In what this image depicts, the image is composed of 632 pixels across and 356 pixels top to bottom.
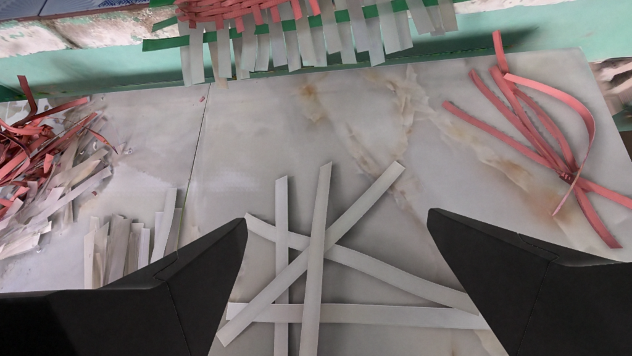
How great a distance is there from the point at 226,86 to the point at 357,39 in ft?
0.60

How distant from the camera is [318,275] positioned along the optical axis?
27.7 centimetres

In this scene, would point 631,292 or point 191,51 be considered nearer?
point 631,292

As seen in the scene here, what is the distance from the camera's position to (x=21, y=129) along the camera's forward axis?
360 millimetres

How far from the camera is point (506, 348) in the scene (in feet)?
0.23

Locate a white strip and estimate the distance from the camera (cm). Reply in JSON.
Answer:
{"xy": [158, 251], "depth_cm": 32.6}

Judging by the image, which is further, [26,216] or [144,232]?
[26,216]

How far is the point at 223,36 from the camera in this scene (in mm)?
295

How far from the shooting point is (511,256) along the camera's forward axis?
67mm

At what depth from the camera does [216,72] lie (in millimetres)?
310

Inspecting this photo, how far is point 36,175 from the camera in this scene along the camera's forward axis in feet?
1.38

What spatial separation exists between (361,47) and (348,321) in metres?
0.32

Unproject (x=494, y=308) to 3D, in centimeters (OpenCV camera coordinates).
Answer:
(5.9, 4.3, 7.5)

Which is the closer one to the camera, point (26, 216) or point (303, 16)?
point (303, 16)

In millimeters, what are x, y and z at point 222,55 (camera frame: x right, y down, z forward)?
(-119, -155, 289)

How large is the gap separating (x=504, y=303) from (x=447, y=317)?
0.24m

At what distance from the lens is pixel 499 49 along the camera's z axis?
1.089 feet

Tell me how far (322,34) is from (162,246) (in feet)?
1.20

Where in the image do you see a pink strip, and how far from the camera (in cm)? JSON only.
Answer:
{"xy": [459, 112], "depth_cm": 33.1}
